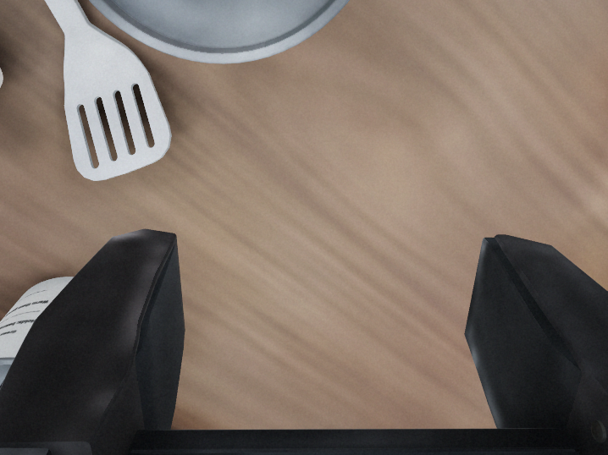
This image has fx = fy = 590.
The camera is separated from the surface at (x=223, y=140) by 209mm.
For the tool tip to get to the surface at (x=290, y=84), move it 6mm to the left, 8mm up and 104mm forward.
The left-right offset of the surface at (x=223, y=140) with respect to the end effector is 29mm to the left.
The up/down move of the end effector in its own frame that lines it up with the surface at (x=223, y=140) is 12mm down.
